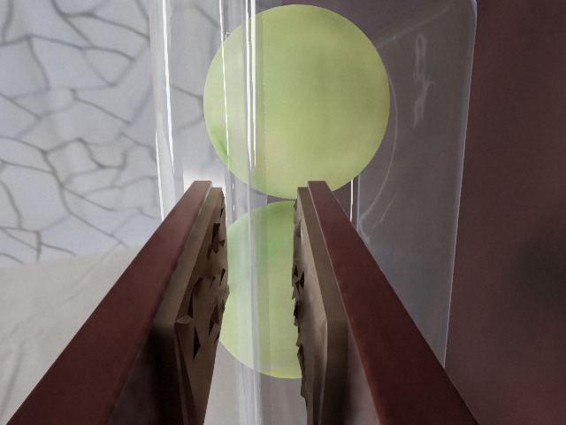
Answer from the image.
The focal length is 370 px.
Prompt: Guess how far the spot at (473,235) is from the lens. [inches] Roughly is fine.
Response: Approx. 4in

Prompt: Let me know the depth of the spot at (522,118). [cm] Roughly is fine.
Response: Approx. 9cm

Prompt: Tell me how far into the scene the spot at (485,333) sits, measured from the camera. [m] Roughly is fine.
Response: Approx. 0.10m

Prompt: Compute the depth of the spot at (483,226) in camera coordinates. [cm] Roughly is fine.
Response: Approx. 10cm

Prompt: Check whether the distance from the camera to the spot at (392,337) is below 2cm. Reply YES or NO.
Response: NO

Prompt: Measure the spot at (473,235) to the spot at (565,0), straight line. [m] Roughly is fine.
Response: Approx. 0.06m

